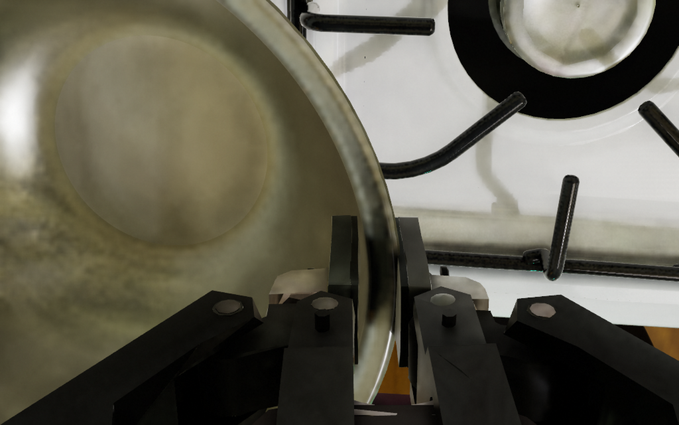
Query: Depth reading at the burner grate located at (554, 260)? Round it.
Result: 31 centimetres or so.
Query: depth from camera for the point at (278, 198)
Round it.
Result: Approximately 27 centimetres.
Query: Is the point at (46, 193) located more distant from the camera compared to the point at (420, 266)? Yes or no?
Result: Yes.
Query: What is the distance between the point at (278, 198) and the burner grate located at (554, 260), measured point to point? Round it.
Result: I get 12 centimetres.
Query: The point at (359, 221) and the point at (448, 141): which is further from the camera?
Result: It's the point at (448, 141).
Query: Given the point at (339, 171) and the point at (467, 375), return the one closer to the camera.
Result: The point at (467, 375) is closer to the camera.
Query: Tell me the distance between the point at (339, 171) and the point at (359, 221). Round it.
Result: ~2 centimetres
